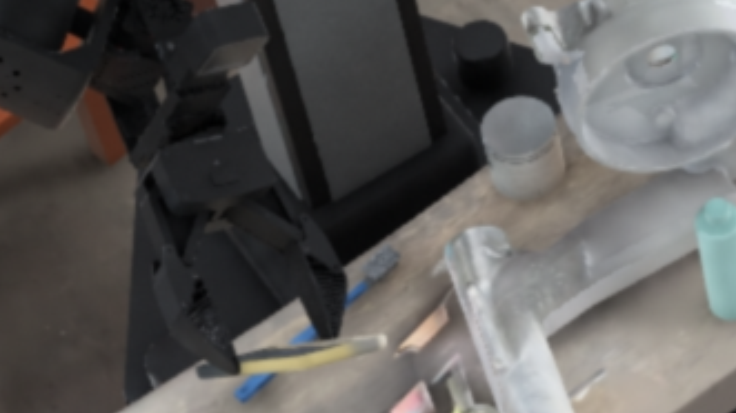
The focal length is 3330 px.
Q: Give me the depth of the spot at x=390, y=74. Give it in meters.
A: 2.89 meters
Q: What's the z-distance of the grey motorcycle piston at x=523, y=129 from the camera in meters?
A: 2.55 meters
Q: Depth check: which is nearer the camera, the yellow rounded slab at x=350, y=347 or the spot at x=374, y=300?
A: The yellow rounded slab at x=350, y=347
Q: Find the distance between the grey metal machine housing at x=619, y=107 and the camera. Give it in meters.
A: 2.47 meters
